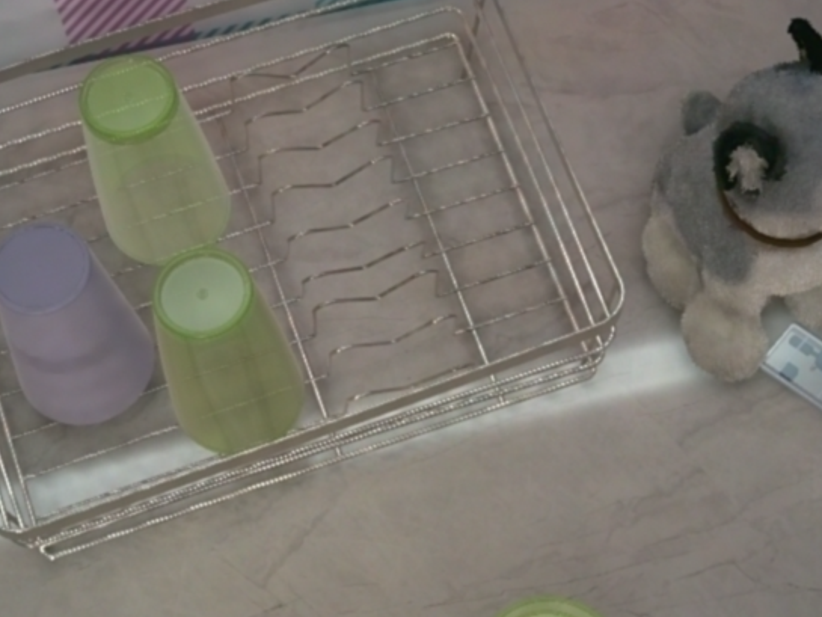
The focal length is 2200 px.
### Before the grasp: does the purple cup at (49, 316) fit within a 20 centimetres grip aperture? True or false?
True

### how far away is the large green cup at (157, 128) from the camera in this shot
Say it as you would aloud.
One hundred thirty-one centimetres

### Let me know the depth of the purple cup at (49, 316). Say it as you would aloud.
One hundred twenty-eight centimetres

